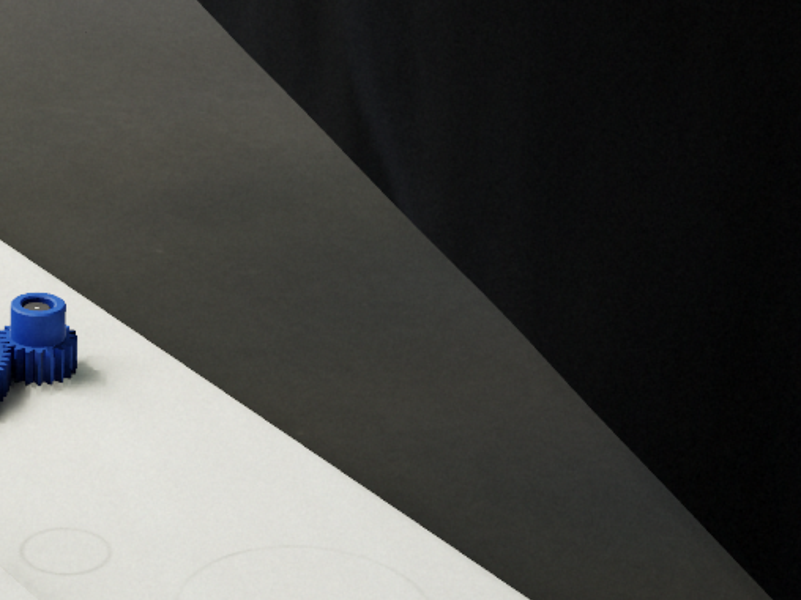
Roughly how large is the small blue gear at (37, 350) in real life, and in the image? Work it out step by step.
Real size ≈ 2.7 cm
Edges: (37, 293), (37, 385)
Apparent size = 385 - 293 = 92 px
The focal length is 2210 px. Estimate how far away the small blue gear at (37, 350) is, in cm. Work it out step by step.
Distance = focal length * real size / apparent size = 2210 * 2.7 / 92 = 64.9 cm
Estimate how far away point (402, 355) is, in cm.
66.2
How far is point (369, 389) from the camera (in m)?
0.641
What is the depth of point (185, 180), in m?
0.777
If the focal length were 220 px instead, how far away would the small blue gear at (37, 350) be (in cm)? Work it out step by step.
Distance = focal length * real size / apparent size = 220 * 2.7 / 92 = 6.5 cm
